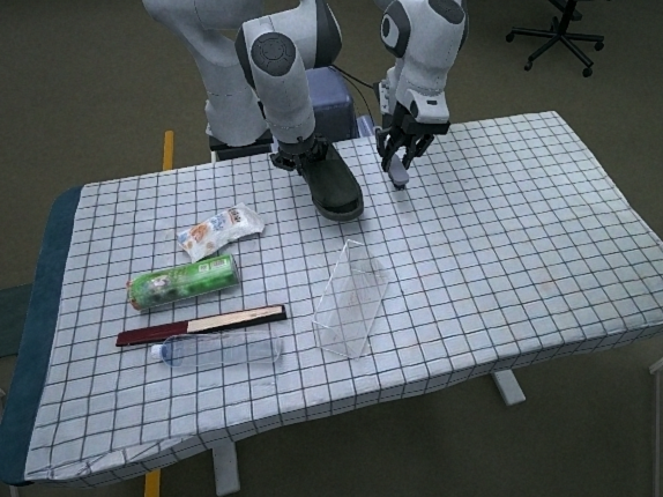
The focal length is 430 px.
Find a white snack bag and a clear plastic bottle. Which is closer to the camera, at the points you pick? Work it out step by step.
White snack bag: pixel (228, 223), depth: about 97.1 cm
Clear plastic bottle: pixel (181, 351), depth: about 77.1 cm
Depths: 77.1 < 97.1
Closer: clear plastic bottle
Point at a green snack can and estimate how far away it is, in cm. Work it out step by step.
Location: (202, 280)
Opposite edges: (176, 267), (184, 299)
Apparent size = sqrt((184 - 176)^2 + (299 - 267)^2) = 33 px
Real size: about 6.7 cm
Depth = focal length * real size / apparent size = 430 * 6.7 / 33 = 87.3 cm
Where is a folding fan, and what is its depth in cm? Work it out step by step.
Location: (209, 320)
Opposite edges: (116, 341), (286, 310)
Apparent size = sqrt((286 - 116)^2 + (341 - 310)^2) = 173 px
Real size: about 33.1 cm
Depth = focal length * real size / apparent size = 430 * 33.1 / 173 = 82.3 cm
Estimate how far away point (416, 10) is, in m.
0.75
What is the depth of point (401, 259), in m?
0.96
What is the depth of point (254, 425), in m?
0.78
